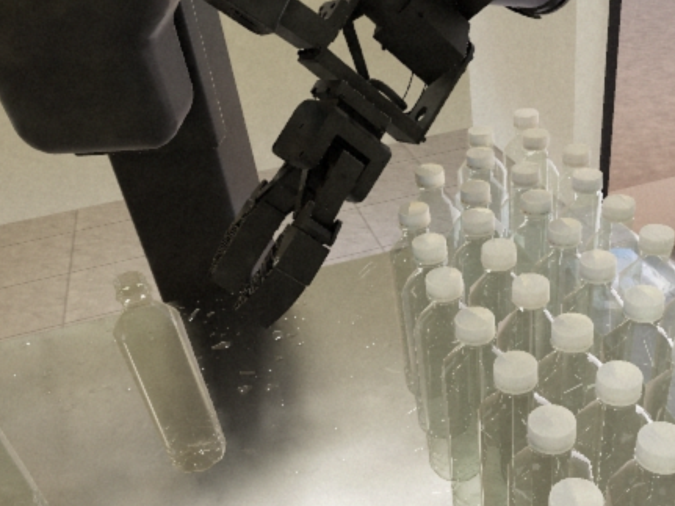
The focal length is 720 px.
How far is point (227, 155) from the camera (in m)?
0.983
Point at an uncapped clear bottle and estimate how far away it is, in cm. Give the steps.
Pixel: (173, 368)
Edge pixels: (134, 384), (195, 357)
Size in the image = sqrt((195 - 134)^2 + (384 - 357)^2) = 67 px
True size ≈ 5.8 cm
Distance = focal length * true size / size in the image = 720 * 5.8 / 67 = 62.3 cm
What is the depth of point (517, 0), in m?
0.659
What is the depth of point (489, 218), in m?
0.640
